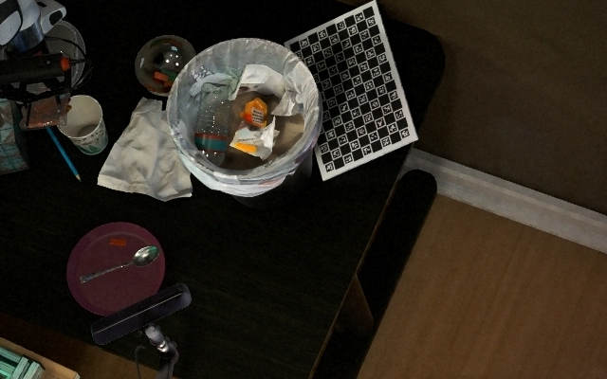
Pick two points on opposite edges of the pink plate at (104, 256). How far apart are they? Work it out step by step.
Actual size ≈ 18.6 cm
Edges: (69, 287), (160, 244)
Apparent size = sqrt((160 - 69)^2 + (287 - 244)^2) = 101 px
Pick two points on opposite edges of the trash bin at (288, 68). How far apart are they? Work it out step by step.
Actual size ≈ 28.7 cm
Edges: (227, 193), (260, 38)
Apparent size = sqrt((260 - 227)^2 + (193 - 38)^2) = 158 px
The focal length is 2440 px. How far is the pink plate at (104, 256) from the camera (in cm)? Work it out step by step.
Depth = focal length * actual size / apparent size = 2440 * 18.6 / 101 = 449.3 cm
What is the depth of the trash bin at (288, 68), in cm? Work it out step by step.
Depth = focal length * actual size / apparent size = 2440 * 28.7 / 158 = 443.2 cm
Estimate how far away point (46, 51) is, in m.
4.374
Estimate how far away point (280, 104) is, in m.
4.416
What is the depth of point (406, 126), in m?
4.510
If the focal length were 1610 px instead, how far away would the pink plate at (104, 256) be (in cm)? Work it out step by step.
Depth = focal length * actual size / apparent size = 1610 * 18.6 / 101 = 296.5 cm
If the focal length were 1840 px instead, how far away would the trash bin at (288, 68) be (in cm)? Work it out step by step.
Depth = focal length * actual size / apparent size = 1840 * 28.7 / 158 = 334.2 cm
